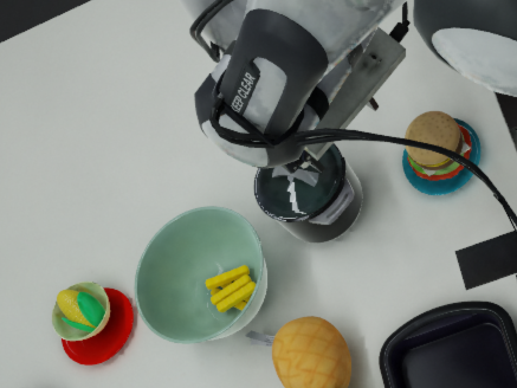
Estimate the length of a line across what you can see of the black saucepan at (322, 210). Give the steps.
Physical span ≈ 10.6 cm
Opposite edges: (301, 239), (352, 170)
Apparent span = √((352 − 301)² + (239 − 170)²) = 86 px
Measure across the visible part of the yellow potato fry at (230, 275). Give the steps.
Physical span ≈ 5.5 cm
Opposite edges: (205, 285), (248, 269)
Apparent span = √((248 − 205)² + (285 − 269)²) = 46 px
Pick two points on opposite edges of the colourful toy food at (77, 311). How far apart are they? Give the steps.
Physical span ≈ 4.8 cm
Opposite edges: (70, 326), (87, 292)
Apparent span = √((87 − 70)² + (326 − 292)²) = 38 px
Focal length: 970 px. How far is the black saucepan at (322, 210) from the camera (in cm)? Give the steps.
Distance = focal length × physical span ÷ apparent span = 970 × 10.6 ÷ 86 = 119.6 cm
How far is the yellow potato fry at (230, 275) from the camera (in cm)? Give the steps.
Distance = focal length × physical span ÷ apparent span = 970 × 5.5 ÷ 46 = 116.0 cm
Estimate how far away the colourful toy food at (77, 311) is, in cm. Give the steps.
Distance = focal length × physical span ÷ apparent span = 970 × 4.8 ÷ 38 = 122.5 cm
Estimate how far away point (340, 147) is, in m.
1.236
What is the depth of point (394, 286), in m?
1.131
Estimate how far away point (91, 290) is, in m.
1.247
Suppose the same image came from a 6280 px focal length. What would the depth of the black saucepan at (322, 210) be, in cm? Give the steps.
Distance = focal length × physical span ÷ apparent span = 6280 × 10.6 ÷ 86 = 774.0 cm
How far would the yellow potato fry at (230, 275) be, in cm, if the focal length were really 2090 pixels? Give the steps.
Distance = focal length × physical span ÷ apparent span = 2090 × 5.5 ÷ 46 = 249.9 cm
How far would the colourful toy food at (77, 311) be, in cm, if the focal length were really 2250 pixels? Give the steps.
Distance = focal length × physical span ÷ apparent span = 2250 × 4.8 ÷ 38 = 284.2 cm
